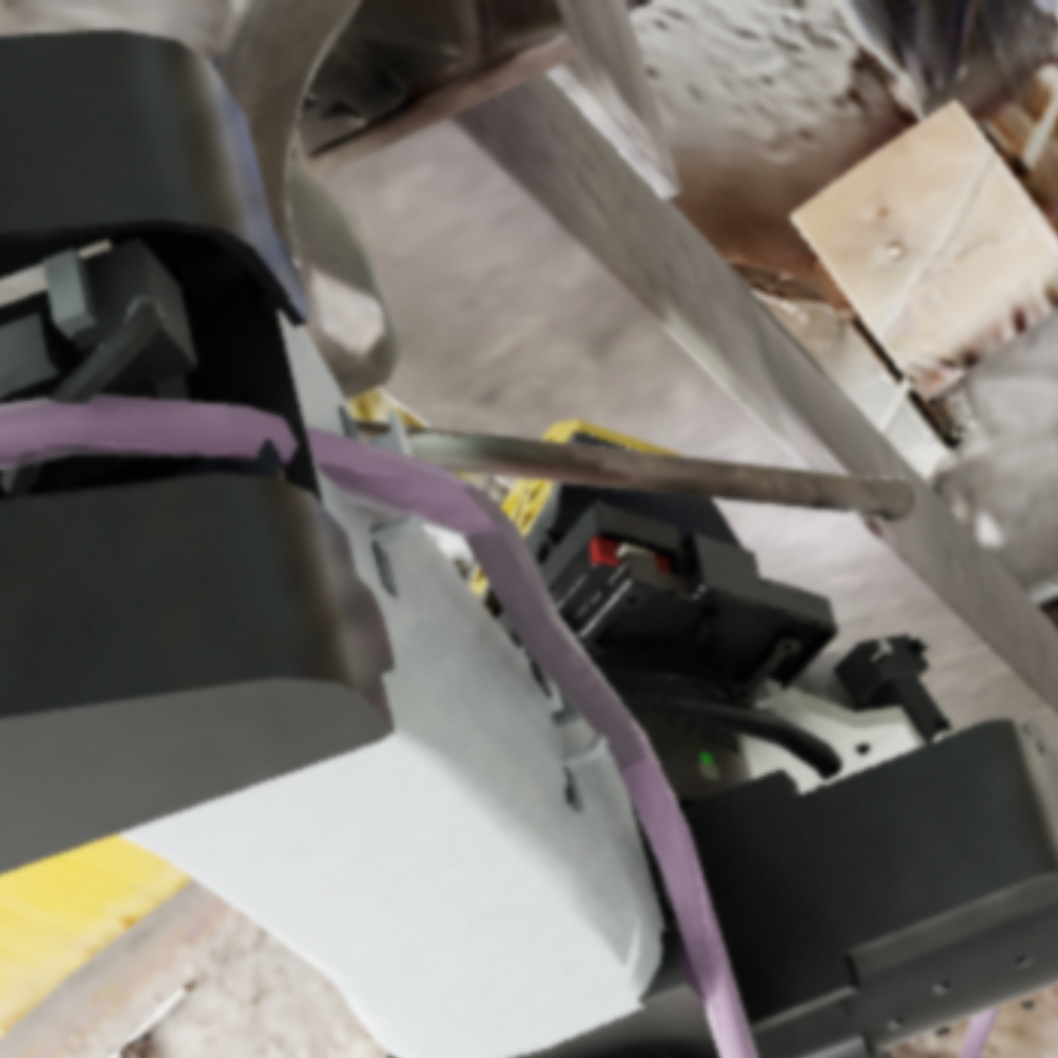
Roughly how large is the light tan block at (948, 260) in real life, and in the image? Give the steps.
Actual size: about 13.1 cm
Edges: (873, 154), (1009, 345)
Size in the image = sqrt((1009 - 873)^2 + (345 - 154)^2) = 234 px
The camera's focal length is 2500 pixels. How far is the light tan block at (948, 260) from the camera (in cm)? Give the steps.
Depth = focal length * actual size / size in the image = 2500 * 13.1 / 234 = 140.0 cm
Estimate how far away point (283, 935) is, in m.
0.397
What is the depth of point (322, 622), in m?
0.277
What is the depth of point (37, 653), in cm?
26.2
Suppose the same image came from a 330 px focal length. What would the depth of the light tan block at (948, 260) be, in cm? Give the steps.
Depth = focal length * actual size / size in the image = 330 * 13.1 / 234 = 18.5 cm
